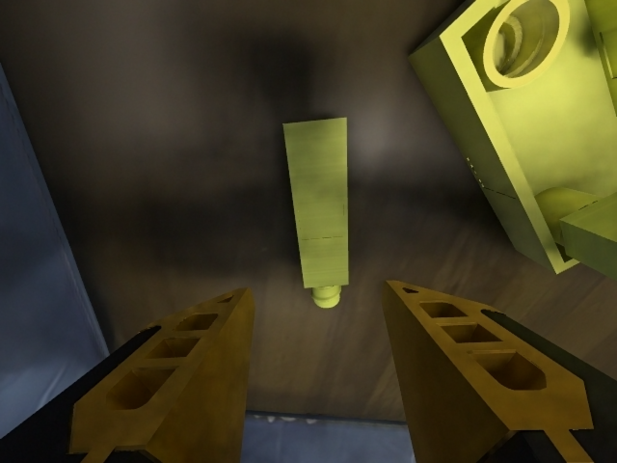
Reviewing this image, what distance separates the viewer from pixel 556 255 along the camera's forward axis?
13.3 cm

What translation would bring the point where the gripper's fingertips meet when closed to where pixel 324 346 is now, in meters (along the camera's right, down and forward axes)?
(0.012, 0.090, 0.121)

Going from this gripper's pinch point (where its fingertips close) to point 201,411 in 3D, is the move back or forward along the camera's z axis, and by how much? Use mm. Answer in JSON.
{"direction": "back", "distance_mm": 47}

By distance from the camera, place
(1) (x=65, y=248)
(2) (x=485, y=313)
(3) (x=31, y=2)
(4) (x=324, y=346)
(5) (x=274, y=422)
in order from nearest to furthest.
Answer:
(2) (x=485, y=313), (3) (x=31, y=2), (1) (x=65, y=248), (4) (x=324, y=346), (5) (x=274, y=422)

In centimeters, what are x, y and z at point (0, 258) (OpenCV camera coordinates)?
(-16.3, 1.4, 11.3)

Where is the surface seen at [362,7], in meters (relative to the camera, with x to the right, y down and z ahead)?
(0.027, -0.109, 0.104)

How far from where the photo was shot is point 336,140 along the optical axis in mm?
103

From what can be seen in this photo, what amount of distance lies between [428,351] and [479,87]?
0.110 metres

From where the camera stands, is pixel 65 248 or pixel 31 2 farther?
pixel 65 248

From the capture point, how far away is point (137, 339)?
0.060 meters

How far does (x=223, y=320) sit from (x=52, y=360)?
6.57 inches

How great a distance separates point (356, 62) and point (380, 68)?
0.54 inches

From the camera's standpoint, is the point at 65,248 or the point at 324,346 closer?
the point at 65,248

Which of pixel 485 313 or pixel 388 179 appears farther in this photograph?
pixel 388 179

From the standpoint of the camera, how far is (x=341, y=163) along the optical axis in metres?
0.108

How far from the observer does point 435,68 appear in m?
0.101

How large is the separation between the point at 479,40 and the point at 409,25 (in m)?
0.036

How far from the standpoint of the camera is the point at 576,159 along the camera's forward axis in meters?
0.132

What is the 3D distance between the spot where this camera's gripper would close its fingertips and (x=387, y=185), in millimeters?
89

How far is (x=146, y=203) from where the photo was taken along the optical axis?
14.7cm

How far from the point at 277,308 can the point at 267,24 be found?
0.192 meters

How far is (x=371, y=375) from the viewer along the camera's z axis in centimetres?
24.0

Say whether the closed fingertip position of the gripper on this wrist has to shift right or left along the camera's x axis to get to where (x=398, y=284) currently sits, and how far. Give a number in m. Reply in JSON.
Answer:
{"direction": "right", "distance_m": 0.032}

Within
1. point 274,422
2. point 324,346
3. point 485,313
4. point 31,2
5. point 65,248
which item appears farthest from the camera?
point 274,422

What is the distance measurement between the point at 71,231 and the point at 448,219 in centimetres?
27.5

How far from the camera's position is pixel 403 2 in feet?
0.340

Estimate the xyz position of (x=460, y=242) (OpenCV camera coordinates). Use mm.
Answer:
(116, 8, 164)
